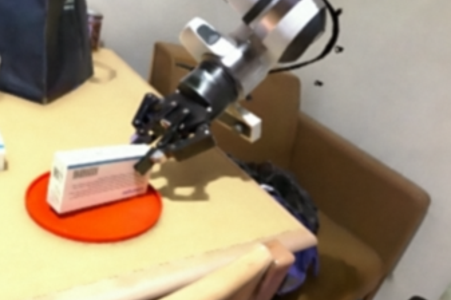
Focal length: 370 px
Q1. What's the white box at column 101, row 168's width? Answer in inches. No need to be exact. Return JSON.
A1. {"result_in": 3}

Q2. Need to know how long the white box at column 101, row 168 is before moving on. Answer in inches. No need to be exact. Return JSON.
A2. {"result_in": 5}

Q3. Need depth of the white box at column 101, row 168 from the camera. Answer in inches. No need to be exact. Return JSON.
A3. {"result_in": 17}

